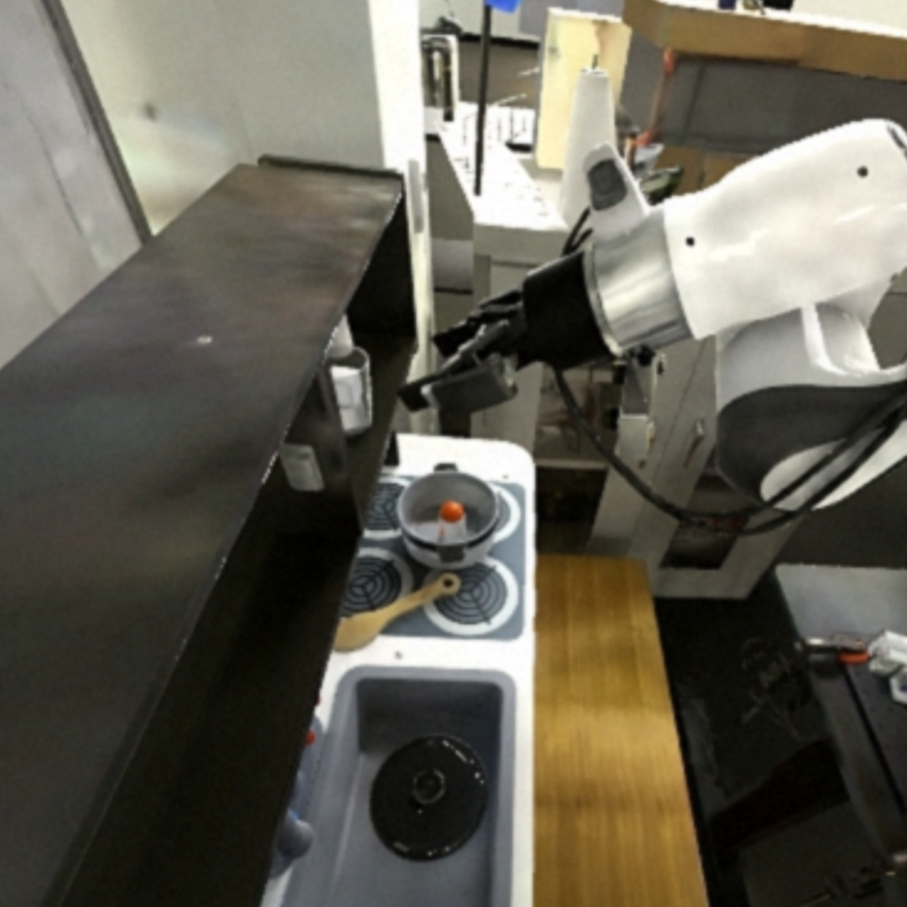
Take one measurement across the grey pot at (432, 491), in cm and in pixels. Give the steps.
Actual size ≈ 13.0 cm
Edges: (401, 493), (492, 543)
Apparent size = √((492 - 401)² + (543 - 493)²) = 104 px
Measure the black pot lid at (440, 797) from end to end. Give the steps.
Actual size ≈ 12.0 cm
Edges: (369, 797), (488, 797)
Apparent size = 488 - 369 = 119 px
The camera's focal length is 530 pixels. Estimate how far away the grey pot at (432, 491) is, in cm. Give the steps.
Depth = focal length × actual size / apparent size = 530 × 13.0 / 104 = 66.2 cm
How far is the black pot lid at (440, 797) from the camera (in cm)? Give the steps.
Depth = focal length × actual size / apparent size = 530 × 12.0 / 119 = 53.4 cm
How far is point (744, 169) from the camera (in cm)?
29.3
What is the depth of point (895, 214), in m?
0.27
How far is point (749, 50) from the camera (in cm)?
73.4
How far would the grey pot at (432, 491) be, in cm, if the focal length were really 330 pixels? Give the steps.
Depth = focal length × actual size / apparent size = 330 × 13.0 / 104 = 41.2 cm
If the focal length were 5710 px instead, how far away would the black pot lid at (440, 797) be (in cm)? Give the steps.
Depth = focal length × actual size / apparent size = 5710 × 12.0 / 119 = 575.8 cm
